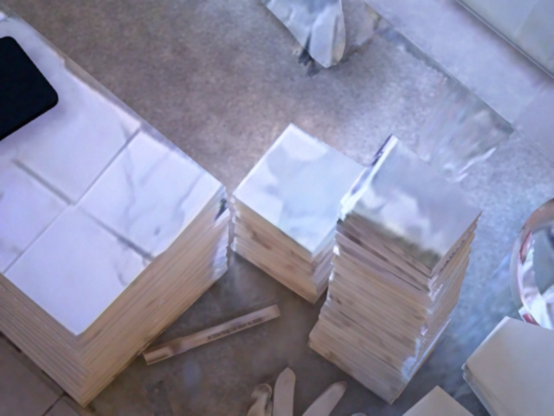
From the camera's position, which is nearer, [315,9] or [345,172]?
[345,172]

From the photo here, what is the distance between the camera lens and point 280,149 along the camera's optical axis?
7.267 ft

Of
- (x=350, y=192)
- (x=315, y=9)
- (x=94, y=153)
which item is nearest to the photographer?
(x=350, y=192)

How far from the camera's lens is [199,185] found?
213.3 cm

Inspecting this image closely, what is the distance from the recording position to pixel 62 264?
210.0cm

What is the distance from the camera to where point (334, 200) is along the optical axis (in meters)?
2.195

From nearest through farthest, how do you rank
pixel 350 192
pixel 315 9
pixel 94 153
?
1. pixel 350 192
2. pixel 94 153
3. pixel 315 9

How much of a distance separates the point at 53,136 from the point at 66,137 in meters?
0.012

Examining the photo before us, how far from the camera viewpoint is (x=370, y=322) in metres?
2.142

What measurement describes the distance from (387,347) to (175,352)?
0.733 ft

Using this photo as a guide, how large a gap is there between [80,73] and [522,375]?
517 millimetres

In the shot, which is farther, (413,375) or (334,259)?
(413,375)

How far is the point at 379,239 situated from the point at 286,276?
0.265 m

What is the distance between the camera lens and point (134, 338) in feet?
7.258

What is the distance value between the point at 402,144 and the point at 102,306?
0.317m

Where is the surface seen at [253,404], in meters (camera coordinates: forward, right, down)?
(2.207, -0.023, 0.192)

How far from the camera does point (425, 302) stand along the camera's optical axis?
205.4 cm

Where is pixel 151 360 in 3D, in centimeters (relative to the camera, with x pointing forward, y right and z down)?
(223.8, -12.4, 15.1)

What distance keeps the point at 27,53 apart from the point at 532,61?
1.800 ft

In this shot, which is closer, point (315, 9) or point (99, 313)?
point (99, 313)

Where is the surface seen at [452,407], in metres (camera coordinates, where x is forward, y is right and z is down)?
(2.133, 0.166, 0.189)

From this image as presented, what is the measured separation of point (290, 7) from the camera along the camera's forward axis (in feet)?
7.809

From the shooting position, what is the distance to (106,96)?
216.7cm
